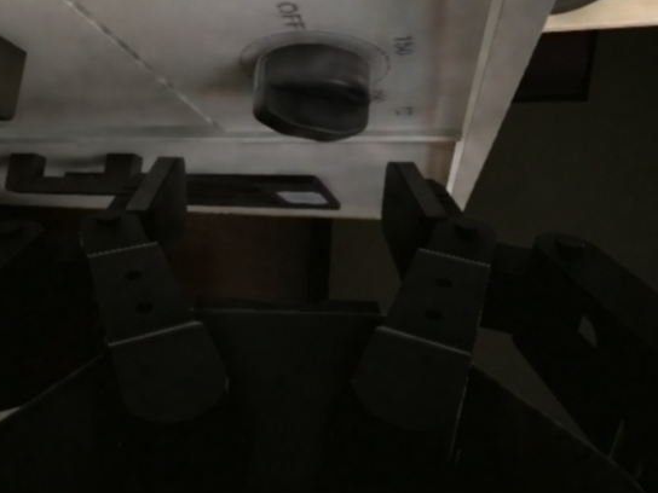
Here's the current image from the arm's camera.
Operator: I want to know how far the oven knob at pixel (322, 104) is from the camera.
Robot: About 18.0 centimeters.
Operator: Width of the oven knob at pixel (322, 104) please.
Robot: Something like 3.9 centimeters.
